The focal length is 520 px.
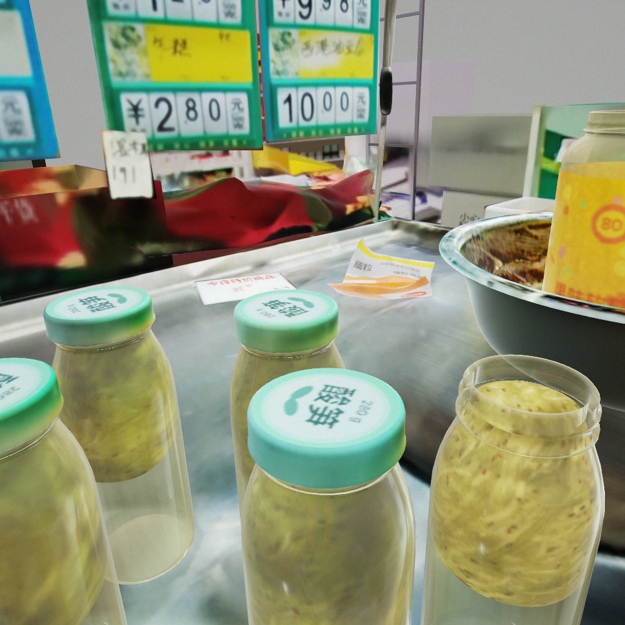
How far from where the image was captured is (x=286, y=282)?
0.785 m

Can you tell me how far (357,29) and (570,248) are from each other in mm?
552

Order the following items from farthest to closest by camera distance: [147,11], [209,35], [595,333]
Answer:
[209,35] → [147,11] → [595,333]

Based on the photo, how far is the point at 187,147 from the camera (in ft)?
2.327

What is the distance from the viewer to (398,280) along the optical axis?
719 mm

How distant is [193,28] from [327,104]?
23.6cm

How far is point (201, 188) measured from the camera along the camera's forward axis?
85.9 cm

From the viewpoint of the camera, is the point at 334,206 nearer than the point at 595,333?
No

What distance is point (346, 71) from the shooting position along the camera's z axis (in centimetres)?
82.1

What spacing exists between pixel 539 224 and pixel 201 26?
1.678 ft

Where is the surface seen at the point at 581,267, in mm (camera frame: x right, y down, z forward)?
(231, -38, 443)

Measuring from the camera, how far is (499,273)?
644 millimetres

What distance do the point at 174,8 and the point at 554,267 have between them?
1.816 ft

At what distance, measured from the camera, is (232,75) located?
718 millimetres

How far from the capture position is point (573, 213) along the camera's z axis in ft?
1.448

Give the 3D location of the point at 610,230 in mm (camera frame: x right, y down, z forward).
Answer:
(240, -66, 416)

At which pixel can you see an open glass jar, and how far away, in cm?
[524,466], 16.8 cm

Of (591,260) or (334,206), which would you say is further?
(334,206)
